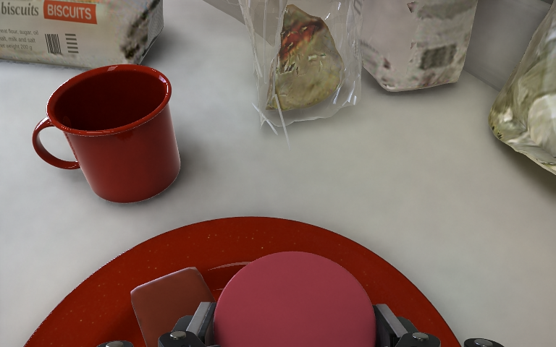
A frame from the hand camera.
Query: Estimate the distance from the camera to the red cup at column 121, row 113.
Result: 15 inches
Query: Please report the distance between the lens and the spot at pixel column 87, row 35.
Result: 19 inches
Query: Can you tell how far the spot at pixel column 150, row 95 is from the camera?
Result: 15 inches
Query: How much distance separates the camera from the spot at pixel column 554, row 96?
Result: 13 inches
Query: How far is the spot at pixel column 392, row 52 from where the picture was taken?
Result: 17 inches
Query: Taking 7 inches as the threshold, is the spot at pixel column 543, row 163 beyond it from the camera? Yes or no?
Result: yes
